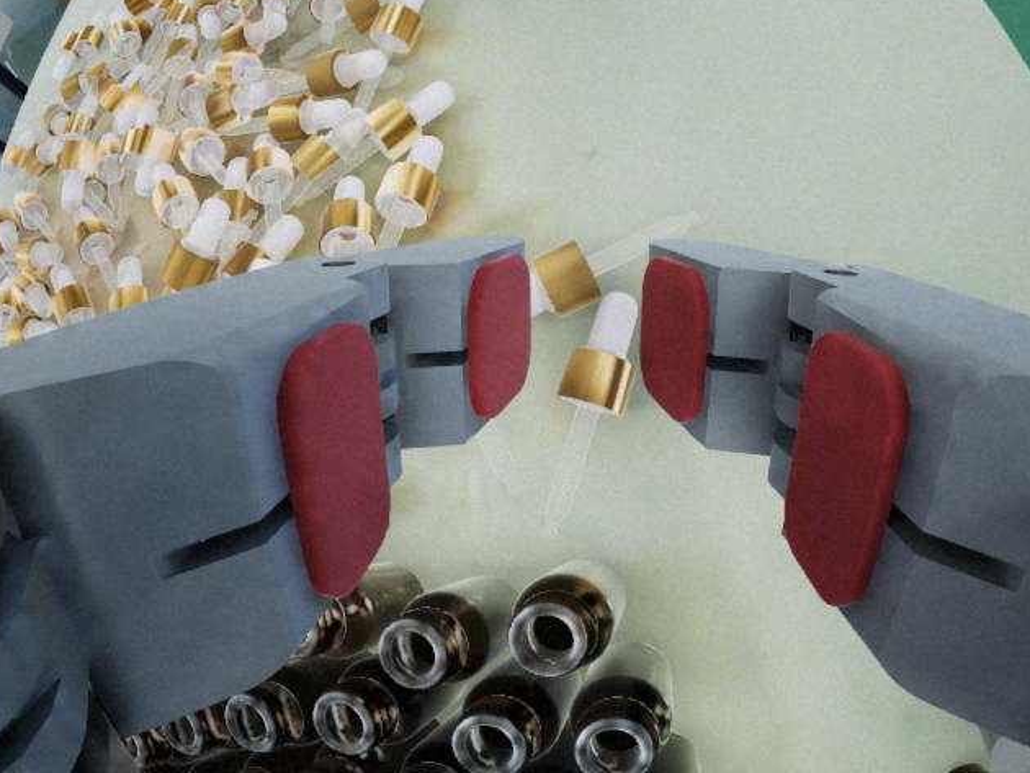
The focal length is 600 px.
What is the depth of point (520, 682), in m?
0.116
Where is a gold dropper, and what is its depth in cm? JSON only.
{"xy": [162, 142], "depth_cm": 22.8}
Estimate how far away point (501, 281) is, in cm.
11.5
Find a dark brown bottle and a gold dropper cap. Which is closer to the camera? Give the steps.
Dark brown bottle: pixel (463, 613), depth: about 12.2 cm
Gold dropper cap: pixel (599, 384), depth: about 15.9 cm
Comparison: 12.2 < 15.9
Closer to the camera: dark brown bottle
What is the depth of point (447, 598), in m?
0.124
